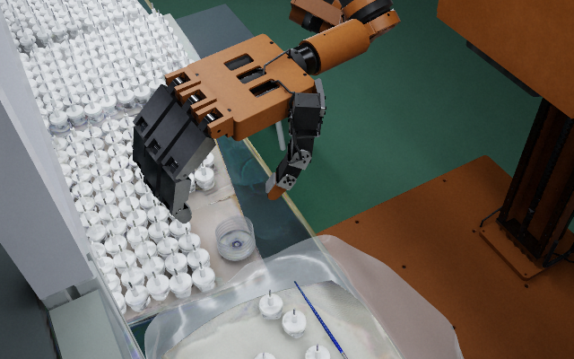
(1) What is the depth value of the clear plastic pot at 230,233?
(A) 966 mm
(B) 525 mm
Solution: A
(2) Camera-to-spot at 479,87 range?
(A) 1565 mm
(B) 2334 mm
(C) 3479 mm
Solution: B
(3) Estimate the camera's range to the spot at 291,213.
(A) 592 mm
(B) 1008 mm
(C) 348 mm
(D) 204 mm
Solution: B
